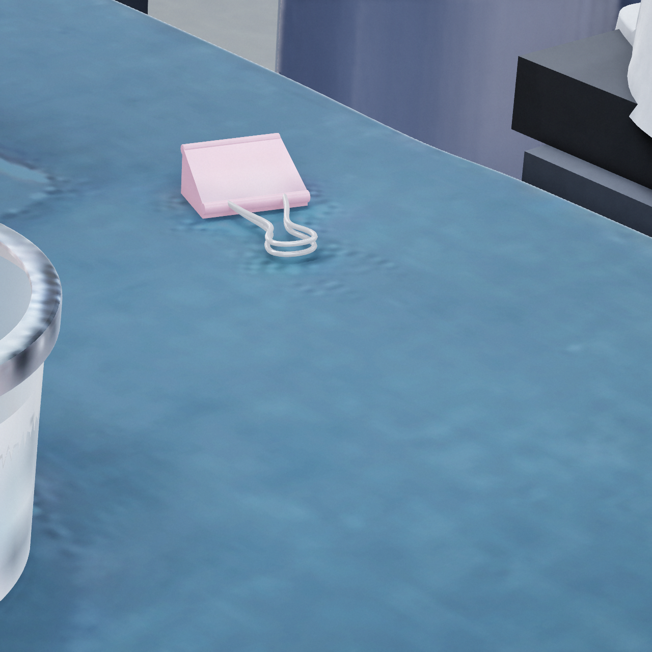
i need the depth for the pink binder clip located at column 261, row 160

I'd say 68.1 centimeters.

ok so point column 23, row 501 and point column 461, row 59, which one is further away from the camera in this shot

Point column 461, row 59 sits farther back.

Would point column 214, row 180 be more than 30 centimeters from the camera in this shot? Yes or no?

yes

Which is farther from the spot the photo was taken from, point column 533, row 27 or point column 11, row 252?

Point column 533, row 27, I'd say.

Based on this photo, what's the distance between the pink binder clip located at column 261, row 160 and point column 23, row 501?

It comes to 21.4 centimeters.

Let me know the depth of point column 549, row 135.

73.6 centimeters or so.

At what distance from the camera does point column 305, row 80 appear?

About 101.0 centimeters from the camera.

